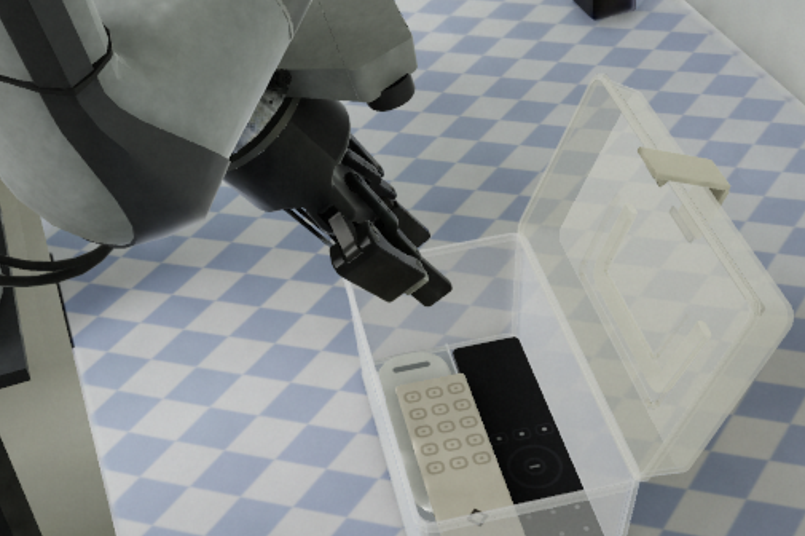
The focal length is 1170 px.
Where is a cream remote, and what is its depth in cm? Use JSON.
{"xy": [459, 476], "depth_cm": 66.3}
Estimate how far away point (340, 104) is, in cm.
64.1
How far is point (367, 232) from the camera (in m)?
0.624
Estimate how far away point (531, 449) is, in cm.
69.7
